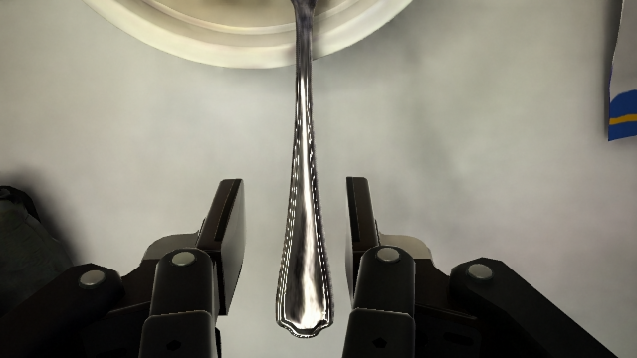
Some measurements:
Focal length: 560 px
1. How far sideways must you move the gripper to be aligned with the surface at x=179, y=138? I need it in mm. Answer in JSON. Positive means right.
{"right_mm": -62}
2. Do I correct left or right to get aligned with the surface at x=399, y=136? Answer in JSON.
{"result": "right"}
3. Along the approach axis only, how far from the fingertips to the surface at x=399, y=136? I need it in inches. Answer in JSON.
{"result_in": 4.3}
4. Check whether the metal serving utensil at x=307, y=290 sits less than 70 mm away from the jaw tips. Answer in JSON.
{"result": true}
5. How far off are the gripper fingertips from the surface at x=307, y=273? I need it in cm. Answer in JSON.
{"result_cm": 3.5}
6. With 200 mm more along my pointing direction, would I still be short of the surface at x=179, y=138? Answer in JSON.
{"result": false}
